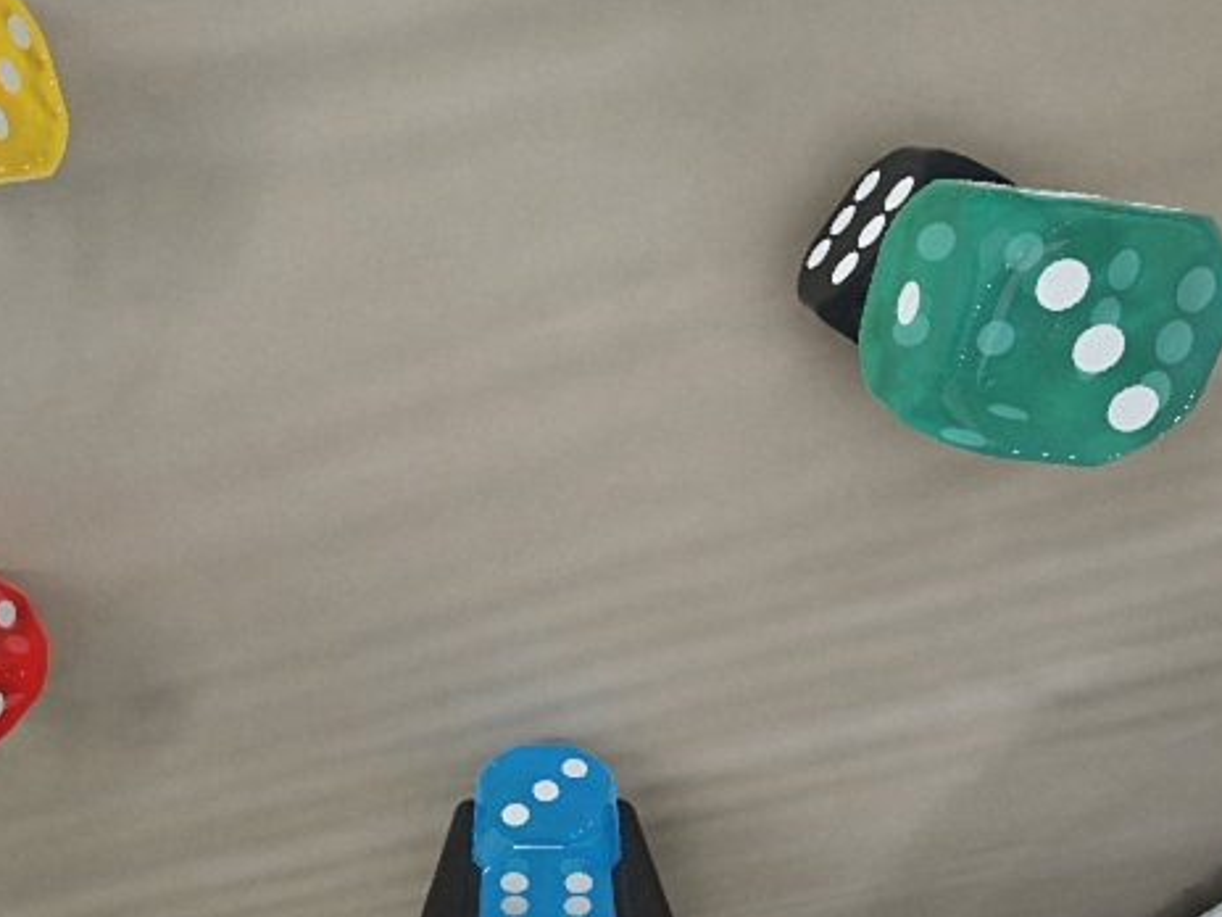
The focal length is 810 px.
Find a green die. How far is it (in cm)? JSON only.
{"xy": [1036, 283], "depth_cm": 4.0}
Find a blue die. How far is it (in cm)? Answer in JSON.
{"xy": [562, 836], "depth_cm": 7.5}
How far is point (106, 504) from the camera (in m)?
0.08
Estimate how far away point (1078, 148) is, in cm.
6.5
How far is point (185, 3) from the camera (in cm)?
6.1
